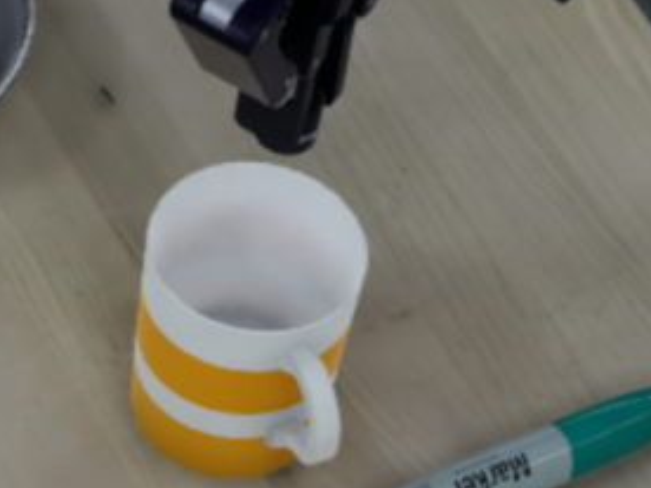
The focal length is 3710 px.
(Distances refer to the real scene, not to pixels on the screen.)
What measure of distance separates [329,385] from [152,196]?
0.535 ft

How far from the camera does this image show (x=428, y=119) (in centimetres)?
135.4

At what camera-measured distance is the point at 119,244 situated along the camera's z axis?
4.251 feet

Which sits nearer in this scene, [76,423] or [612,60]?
[76,423]

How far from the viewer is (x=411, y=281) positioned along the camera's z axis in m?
1.30

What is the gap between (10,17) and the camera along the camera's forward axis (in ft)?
4.33

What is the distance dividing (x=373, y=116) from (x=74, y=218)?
0.12m

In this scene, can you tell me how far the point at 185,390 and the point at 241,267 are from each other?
6.5cm

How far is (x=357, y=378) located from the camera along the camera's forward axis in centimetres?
127.2

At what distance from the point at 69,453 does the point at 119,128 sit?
14.7 cm

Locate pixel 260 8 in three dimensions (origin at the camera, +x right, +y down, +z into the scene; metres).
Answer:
(-0.018, -0.066, 1.039)

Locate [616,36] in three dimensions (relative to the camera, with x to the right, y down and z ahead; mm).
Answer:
(109, -78, 1394)

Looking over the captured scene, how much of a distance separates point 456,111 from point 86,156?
140mm

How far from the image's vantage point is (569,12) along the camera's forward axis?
1399mm

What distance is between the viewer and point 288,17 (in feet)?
3.57

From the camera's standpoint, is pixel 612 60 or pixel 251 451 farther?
pixel 612 60

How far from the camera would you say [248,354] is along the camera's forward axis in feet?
3.87

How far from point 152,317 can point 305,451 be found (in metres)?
0.07

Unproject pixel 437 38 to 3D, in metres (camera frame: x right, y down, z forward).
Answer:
(0.042, -0.076, 1.381)

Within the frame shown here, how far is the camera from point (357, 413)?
1263 mm
